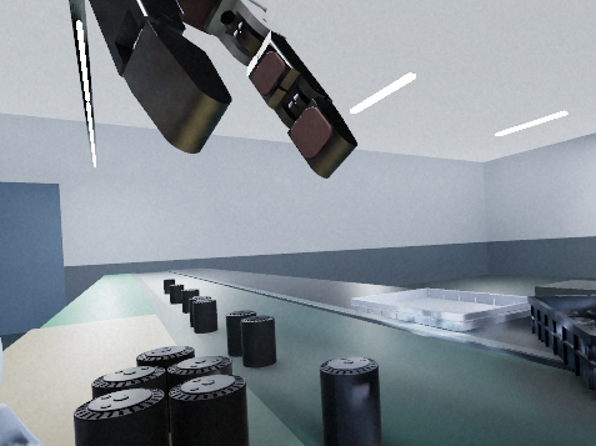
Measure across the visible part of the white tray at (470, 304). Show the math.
Real size ≈ 47.1 cm
Edges: (351, 301), (527, 316)
Size in pixels = sqrt((527 - 351)^2 + (316 - 301)^2) = 177 px
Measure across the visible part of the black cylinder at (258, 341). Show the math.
Real size ≈ 8.9 cm
Edges: (257, 316), (260, 367)
Size in pixels = sqrt((260 - 257)^2 + (367 - 316)^2) = 51 px
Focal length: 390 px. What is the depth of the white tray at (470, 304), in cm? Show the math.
Depth = focal length * real size / size in pixels = 390 * 47.1 / 177 = 103.8 cm
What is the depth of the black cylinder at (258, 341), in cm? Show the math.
Depth = focal length * real size / size in pixels = 390 * 8.9 / 51 = 68.1 cm
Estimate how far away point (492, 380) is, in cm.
56.4
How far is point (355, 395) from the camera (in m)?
0.374
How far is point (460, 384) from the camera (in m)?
0.556
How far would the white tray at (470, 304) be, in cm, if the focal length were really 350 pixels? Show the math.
Depth = focal length * real size / size in pixels = 350 * 47.1 / 177 = 93.1 cm
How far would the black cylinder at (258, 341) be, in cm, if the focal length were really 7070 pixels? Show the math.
Depth = focal length * real size / size in pixels = 7070 * 8.9 / 51 = 1233.8 cm
